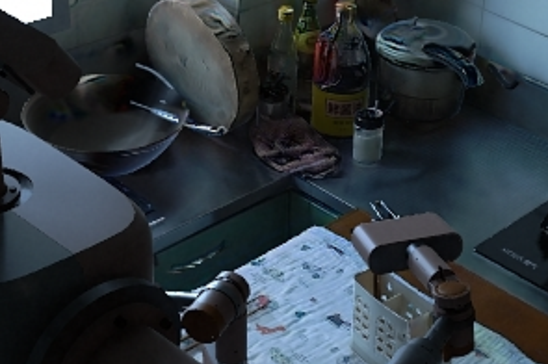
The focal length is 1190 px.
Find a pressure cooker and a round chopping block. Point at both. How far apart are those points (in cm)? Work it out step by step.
Pressure cooker: pixel (411, 69), depth ≈ 260.8 cm
Round chopping block: pixel (212, 62), depth ≈ 242.2 cm
Gap in the image plane ≈ 39.9 cm
Depth gap = 260.8 - 242.2 = 18.6 cm
Distance = sqrt(gap in the image plane^2 + depth gap^2) = sqrt(39.9^2 + 18.6^2) = 44.0 cm
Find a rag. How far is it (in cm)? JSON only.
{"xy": [277, 151], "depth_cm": 249.7}
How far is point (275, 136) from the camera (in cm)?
254.4
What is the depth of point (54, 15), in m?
2.499
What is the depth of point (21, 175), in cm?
119.0
